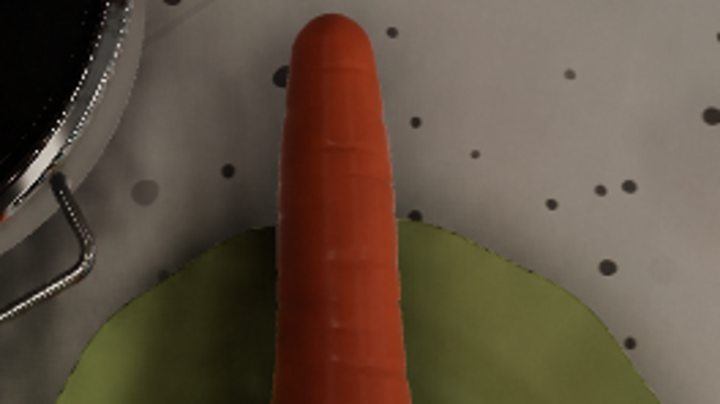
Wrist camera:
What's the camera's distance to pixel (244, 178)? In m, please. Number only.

0.198

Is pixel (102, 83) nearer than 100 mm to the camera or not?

No

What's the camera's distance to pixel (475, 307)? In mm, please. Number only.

186

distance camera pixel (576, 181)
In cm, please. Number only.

19.9

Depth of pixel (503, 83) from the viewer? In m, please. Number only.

0.202

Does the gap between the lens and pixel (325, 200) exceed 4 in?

Yes

